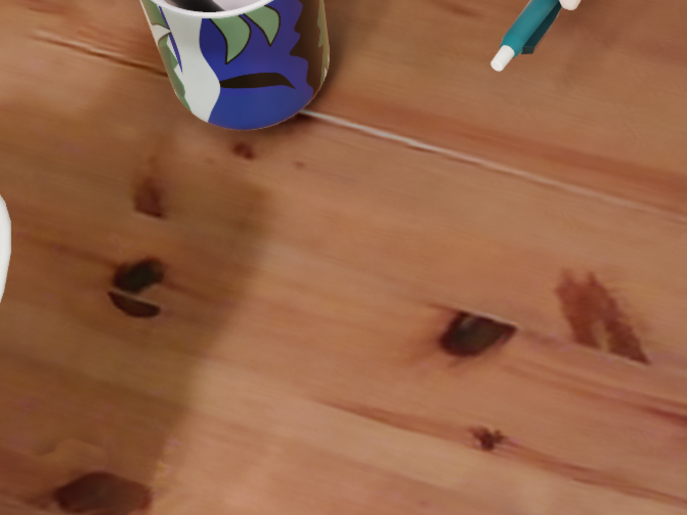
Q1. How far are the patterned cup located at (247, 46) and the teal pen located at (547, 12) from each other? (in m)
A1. 0.13 m

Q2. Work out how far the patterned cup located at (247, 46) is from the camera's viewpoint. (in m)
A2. 1.47 m

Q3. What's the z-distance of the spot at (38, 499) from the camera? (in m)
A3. 1.45 m

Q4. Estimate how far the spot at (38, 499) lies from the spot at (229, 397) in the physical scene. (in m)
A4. 0.09 m

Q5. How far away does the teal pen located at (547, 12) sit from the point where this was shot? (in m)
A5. 1.47 m

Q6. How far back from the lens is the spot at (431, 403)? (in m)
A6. 1.45 m

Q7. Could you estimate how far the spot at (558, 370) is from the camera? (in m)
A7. 1.45 m

